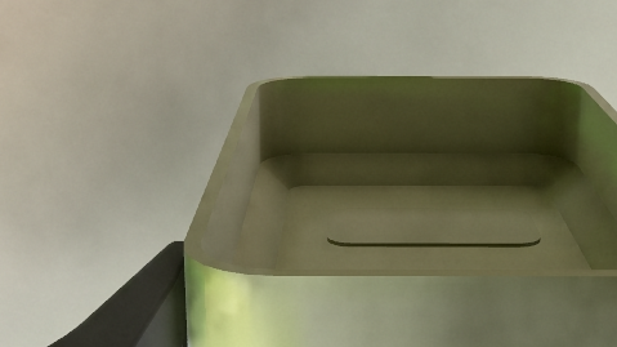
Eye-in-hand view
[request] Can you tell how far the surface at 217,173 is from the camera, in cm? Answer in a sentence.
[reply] The z-distance from the camera to the surface at 217,173 is 16.5 centimeters.
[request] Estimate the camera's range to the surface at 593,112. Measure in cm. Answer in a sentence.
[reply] Along the camera's viewing axis, the surface at 593,112 is 20.9 centimeters out.
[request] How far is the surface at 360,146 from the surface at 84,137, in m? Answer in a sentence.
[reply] A straight line from the surface at 360,146 to the surface at 84,137 would be 0.595 meters long.
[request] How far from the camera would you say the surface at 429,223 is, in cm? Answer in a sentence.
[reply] From where the picture was taken, the surface at 429,223 is about 20.4 centimeters away.
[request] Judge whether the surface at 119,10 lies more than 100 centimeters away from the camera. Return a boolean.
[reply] false
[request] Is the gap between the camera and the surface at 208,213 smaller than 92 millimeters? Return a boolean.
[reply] false
